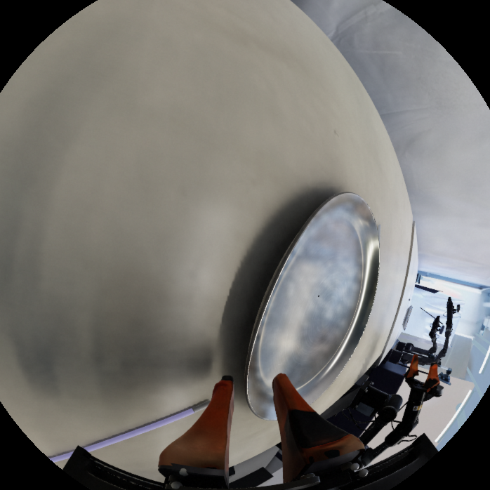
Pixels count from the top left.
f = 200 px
To bring the tool in line with the point at <388, 234>, nudge it right.
To bring the tool in line with the metal plate near <326, 304>, nudge it right.
To bring the tool in line with the point at <325, 245>, nudge it right.
To bring the tool in line with the point at <267, 401>, nudge it right.
The camera is separated from the metal plate near <326, 304> by 191 mm.
For the arm to point straight at the metal plate near <326, 304>, its up/down shift in the gripper's own frame is 13 mm up.
For the fingertips to be even with the point at <267, 401>, the arm must advance 37 mm.
